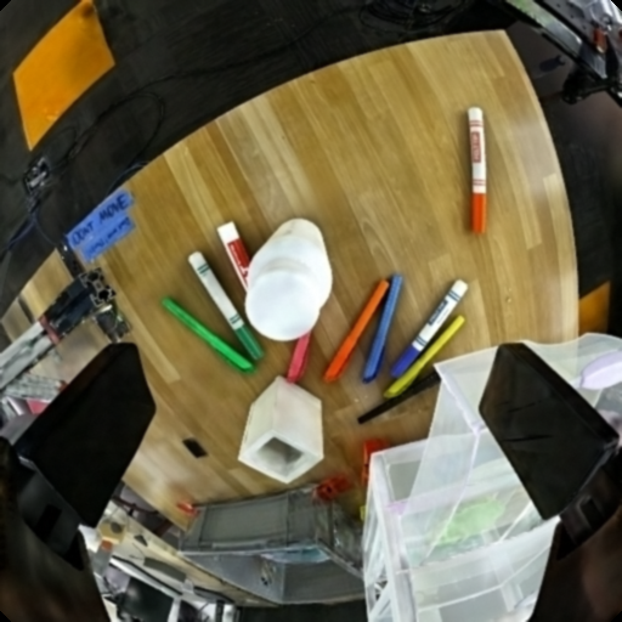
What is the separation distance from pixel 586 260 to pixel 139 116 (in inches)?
83.41

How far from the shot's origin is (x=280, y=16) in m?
0.703

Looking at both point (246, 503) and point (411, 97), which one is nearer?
point (411, 97)

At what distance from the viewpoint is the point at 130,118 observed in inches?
33.04

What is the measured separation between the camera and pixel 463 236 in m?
0.290

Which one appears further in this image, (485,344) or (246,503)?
(246,503)

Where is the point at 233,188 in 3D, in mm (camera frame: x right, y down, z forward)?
(-77, -123, 275)

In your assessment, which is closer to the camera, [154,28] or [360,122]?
[360,122]

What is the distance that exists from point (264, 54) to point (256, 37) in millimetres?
92

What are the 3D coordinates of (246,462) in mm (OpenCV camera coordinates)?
(-71, 164, 290)

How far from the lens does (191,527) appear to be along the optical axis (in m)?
0.436

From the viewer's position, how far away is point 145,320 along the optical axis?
33.0cm

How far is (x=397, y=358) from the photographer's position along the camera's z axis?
0.348m

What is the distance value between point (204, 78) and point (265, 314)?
3.734 feet

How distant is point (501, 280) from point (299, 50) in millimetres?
1030

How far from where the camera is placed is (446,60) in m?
0.214

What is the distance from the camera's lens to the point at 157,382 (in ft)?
1.201

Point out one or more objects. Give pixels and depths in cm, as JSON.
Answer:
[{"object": "white square pen holder", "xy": [269, 436], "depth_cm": 27.4}, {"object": "grey plastic bin", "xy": [266, 518], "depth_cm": 41.3}, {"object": "red marker", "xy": [236, 256], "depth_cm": 28.4}, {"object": "white marker", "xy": [227, 312], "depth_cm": 31.0}, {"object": "white bottle", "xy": [294, 244], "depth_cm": 15.6}]
